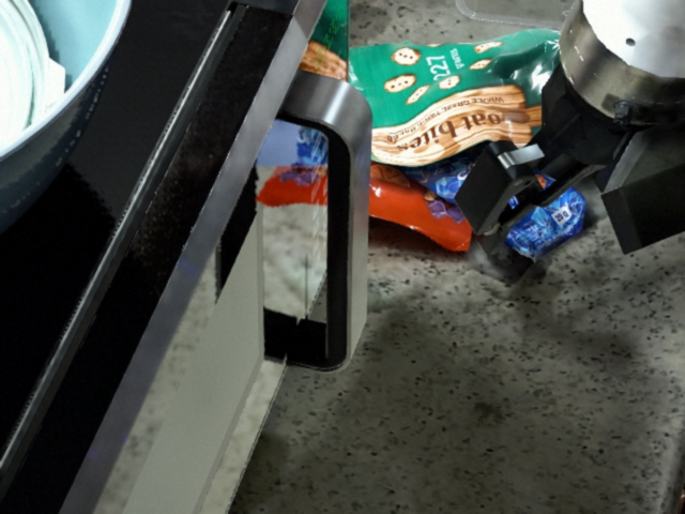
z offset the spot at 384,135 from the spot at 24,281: 1.4 feet
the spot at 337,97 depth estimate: 3.5 feet
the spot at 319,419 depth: 4.1 feet
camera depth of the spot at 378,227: 4.4 feet
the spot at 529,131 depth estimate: 4.4 feet
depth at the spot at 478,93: 4.4 feet
